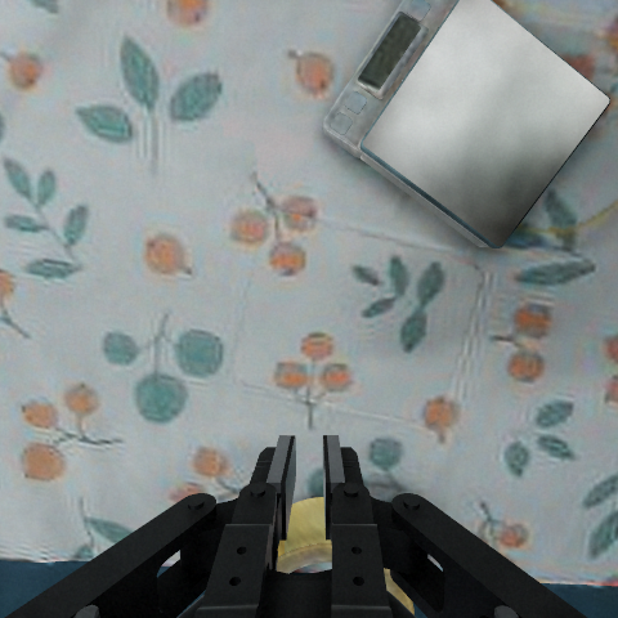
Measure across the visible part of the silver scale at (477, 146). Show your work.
True size ≈ 12.2 cm
Edge pixels: (374, 42), (555, 176)
Size in pixels = √((555 − 374)² + (176 − 42)²) = 225 px
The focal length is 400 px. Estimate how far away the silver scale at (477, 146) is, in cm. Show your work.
Distance = focal length × true size / size in pixels = 400 × 12.2 / 225 = 21.7 cm
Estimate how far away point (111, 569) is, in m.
0.098
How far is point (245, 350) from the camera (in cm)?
24.7
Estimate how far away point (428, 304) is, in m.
0.245
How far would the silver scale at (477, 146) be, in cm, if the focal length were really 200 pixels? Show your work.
Distance = focal length × true size / size in pixels = 200 × 12.2 / 225 = 10.8 cm
